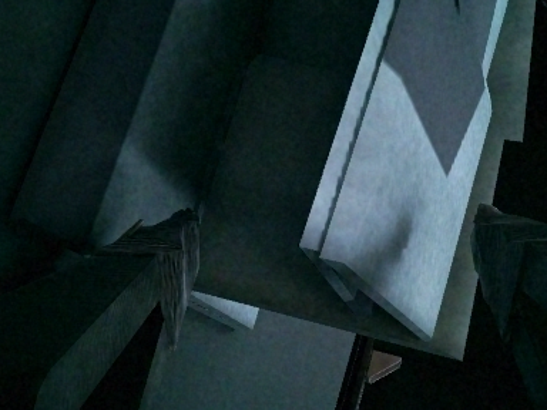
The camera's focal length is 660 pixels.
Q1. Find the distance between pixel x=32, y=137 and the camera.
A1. 127 mm

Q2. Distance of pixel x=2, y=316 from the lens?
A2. 90 mm

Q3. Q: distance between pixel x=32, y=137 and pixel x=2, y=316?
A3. 47 mm

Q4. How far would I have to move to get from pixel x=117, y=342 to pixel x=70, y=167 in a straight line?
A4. 46 mm

